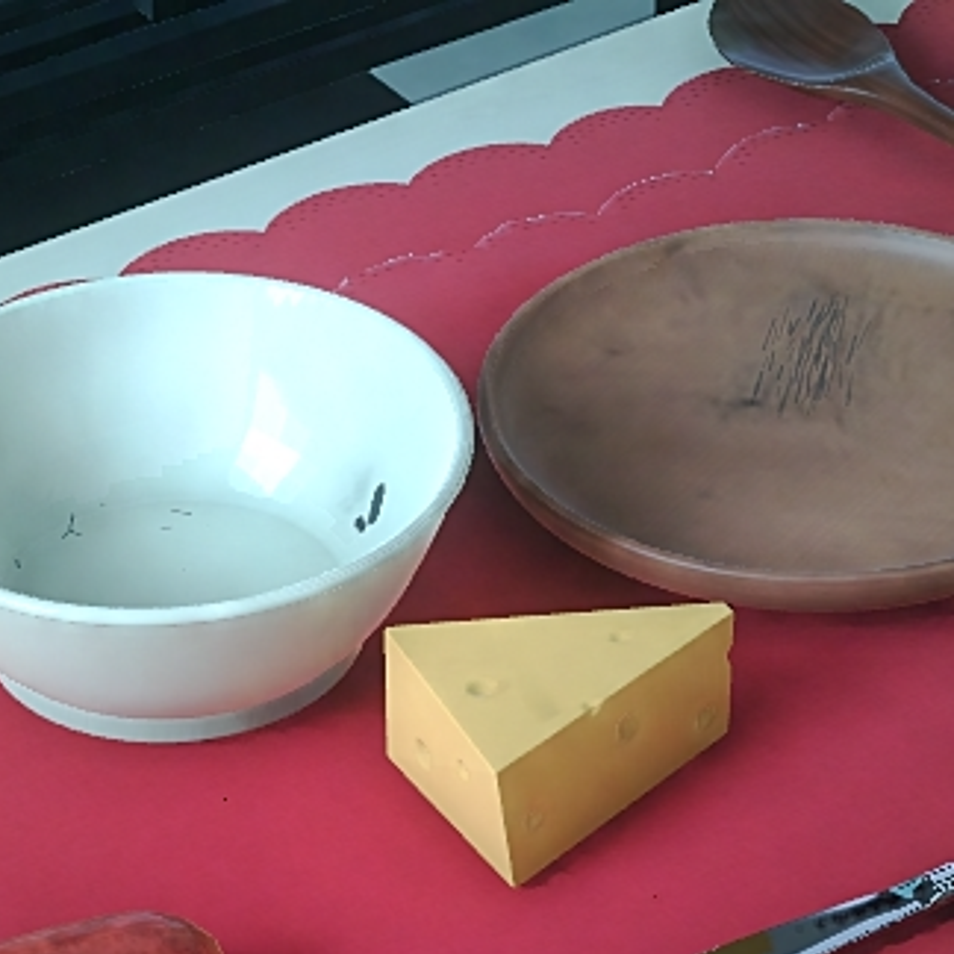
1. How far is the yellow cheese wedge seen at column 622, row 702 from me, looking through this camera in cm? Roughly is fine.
94 cm.
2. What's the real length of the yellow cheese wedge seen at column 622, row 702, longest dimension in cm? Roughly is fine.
7 cm.
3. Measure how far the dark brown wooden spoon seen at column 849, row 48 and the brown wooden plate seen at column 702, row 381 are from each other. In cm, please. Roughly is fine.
16 cm.
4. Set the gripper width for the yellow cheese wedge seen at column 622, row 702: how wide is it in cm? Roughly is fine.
5 cm.
